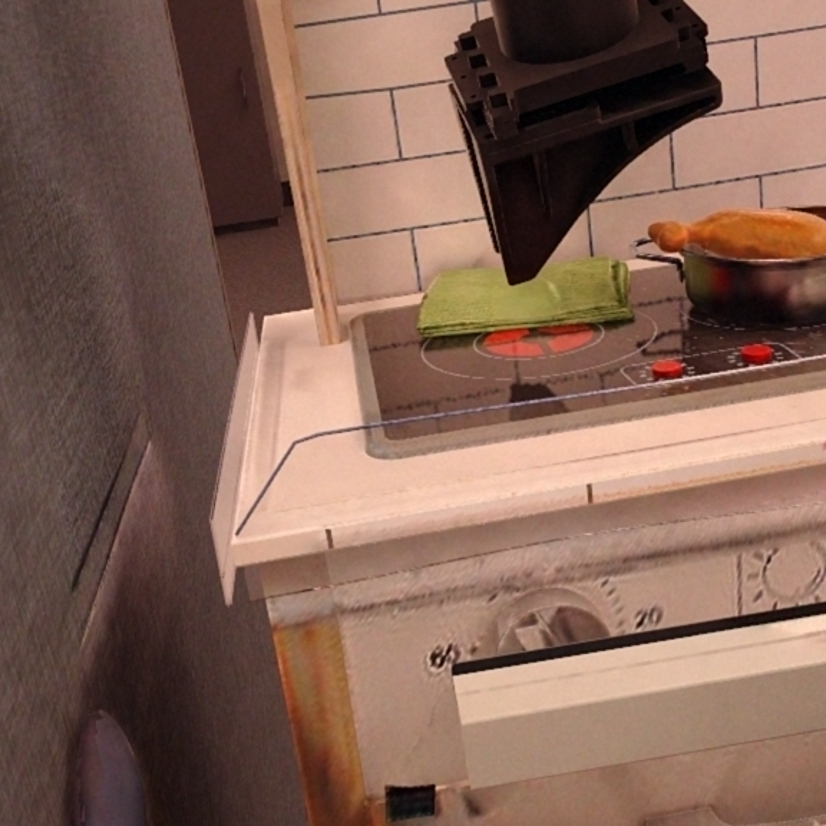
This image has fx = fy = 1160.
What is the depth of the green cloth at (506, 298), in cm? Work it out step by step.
Real size ≈ 10.4 cm
Opposite edges: (420, 307), (627, 286)
Size in pixels = sqrt((627 - 420)^2 + (307 - 286)^2) = 208 px
Distance = focal length * real size / size in pixels = 1160 * 10.4 / 208 = 58.0 cm
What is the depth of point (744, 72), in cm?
62.7
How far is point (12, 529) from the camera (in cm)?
40.9
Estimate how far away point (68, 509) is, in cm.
48.6
